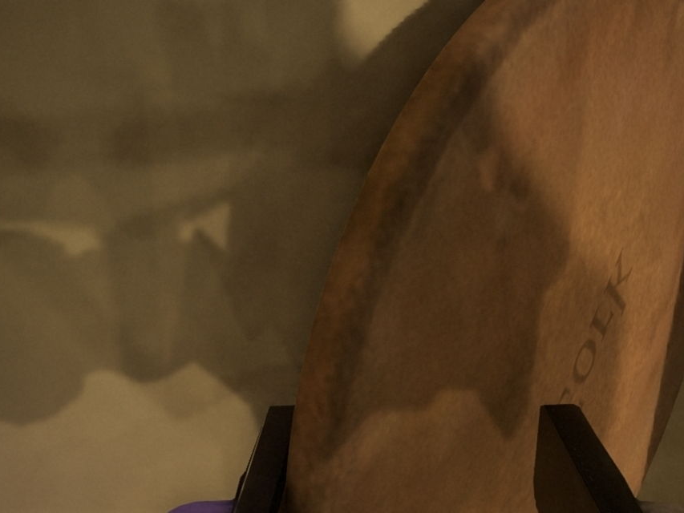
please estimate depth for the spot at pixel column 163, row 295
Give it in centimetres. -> 13
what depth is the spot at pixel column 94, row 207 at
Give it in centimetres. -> 12
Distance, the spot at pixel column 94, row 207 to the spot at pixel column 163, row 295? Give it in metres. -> 0.02
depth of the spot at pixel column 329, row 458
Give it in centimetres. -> 10
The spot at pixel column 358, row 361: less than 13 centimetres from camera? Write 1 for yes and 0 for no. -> 1
